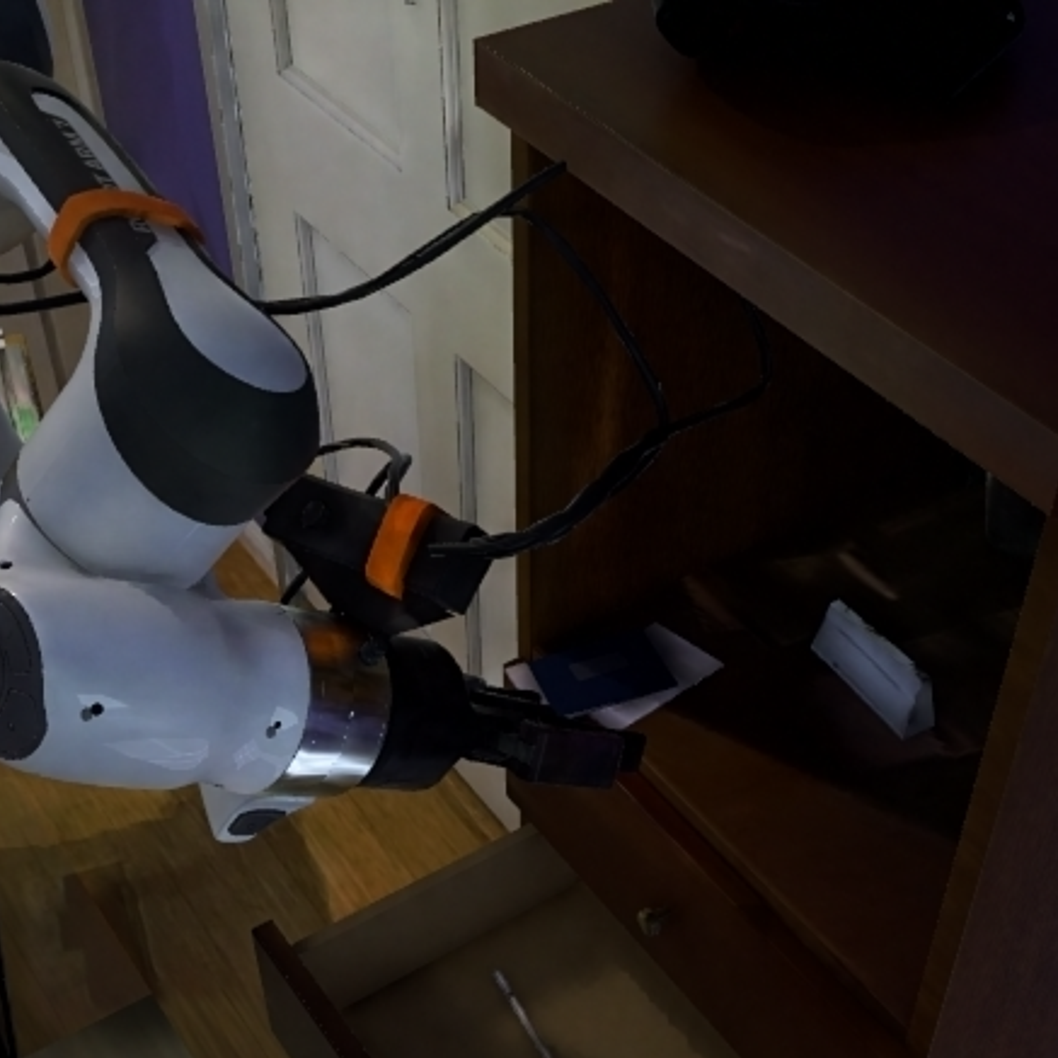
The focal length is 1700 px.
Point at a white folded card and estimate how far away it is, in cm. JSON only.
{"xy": [851, 654], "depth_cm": 102.0}
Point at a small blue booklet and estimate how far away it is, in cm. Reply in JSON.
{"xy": [635, 667], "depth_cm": 102.8}
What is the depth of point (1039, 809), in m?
0.738
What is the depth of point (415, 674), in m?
0.793
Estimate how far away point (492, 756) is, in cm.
82.6
